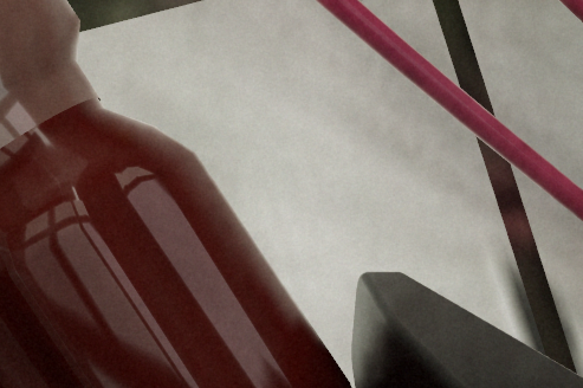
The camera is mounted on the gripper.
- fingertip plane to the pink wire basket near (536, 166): 0.046 m
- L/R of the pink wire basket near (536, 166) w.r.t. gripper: right
